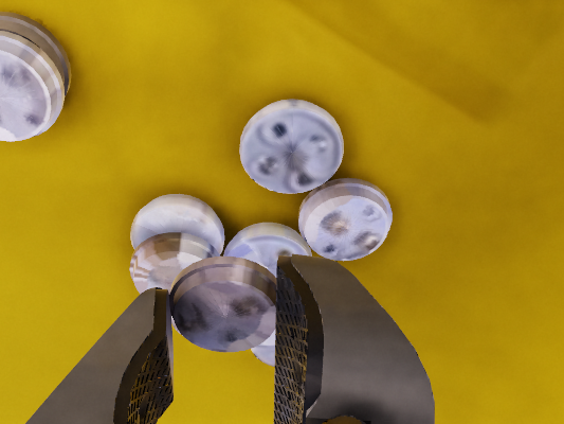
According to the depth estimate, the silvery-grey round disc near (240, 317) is 13.8 centimeters from the camera.
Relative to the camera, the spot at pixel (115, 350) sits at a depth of 11.7 centimeters.
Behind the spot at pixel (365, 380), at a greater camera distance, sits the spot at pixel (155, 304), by 3.1 centimeters.
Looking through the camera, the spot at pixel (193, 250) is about 16.8 centimeters away.
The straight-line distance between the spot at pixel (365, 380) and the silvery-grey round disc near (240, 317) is 4.8 centimeters.
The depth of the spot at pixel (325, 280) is 10.7 centimeters.
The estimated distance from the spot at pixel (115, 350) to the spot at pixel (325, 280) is 4.2 centimeters.
